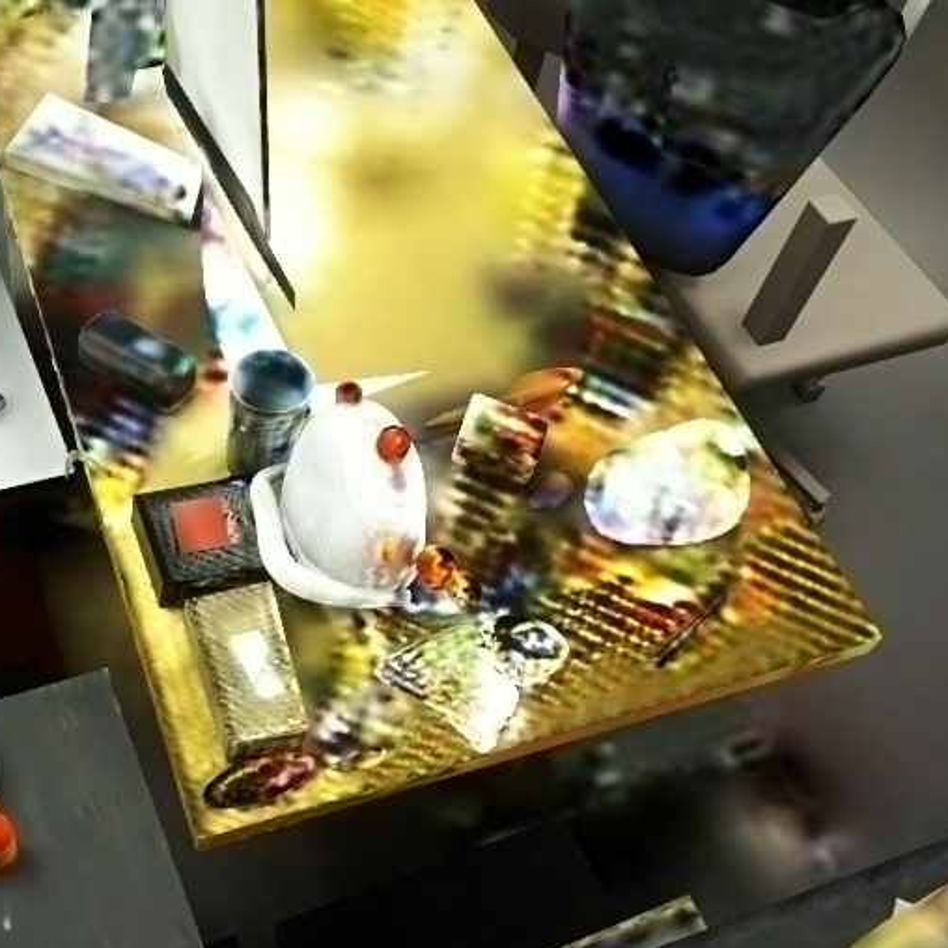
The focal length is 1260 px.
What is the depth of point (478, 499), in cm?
137.9
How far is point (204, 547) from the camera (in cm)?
123.6
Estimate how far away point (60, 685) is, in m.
1.204
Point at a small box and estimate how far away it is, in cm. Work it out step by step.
Location: (250, 672)
Edges: (224, 591), (266, 753)
Size in the image = √((266 − 224)² + (753 − 591)²) = 167 px
Physical size ≈ 16.4 cm
Depth = focal length × physical size / size in the image = 1260 × 16.4 / 167 = 123.7 cm
